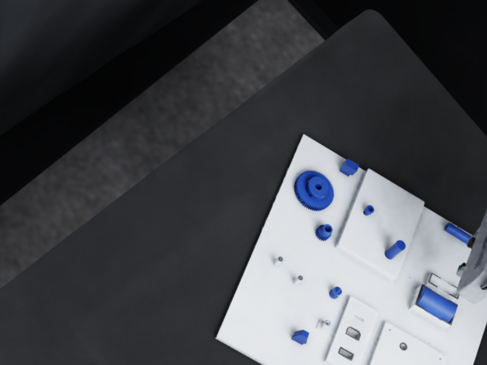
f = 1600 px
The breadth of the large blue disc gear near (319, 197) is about 0.2 ft.
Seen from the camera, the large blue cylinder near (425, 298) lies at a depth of 7.8 ft.
